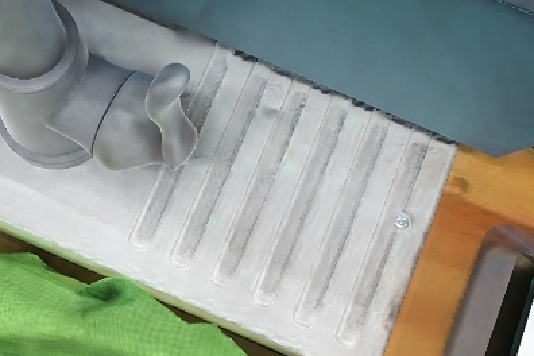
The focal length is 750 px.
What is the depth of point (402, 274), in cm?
30.2
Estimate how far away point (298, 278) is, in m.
0.301
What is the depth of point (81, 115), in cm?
25.6
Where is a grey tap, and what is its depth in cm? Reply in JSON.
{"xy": [130, 124], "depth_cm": 25.1}
